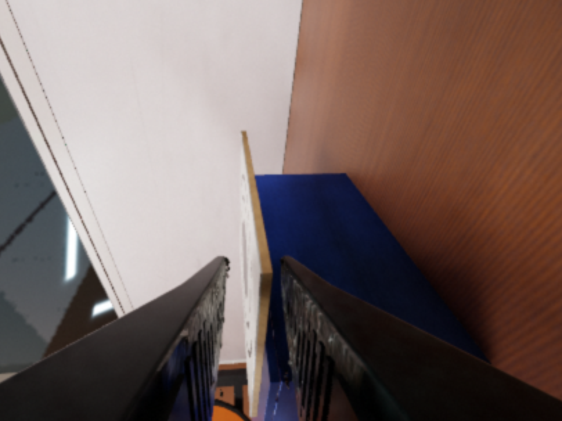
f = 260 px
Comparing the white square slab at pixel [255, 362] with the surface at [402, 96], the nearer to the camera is the white square slab at pixel [255, 362].
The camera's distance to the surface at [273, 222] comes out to 6.3 inches.
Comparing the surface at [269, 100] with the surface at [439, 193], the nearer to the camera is the surface at [439, 193].
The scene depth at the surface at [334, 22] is 8.6 inches.
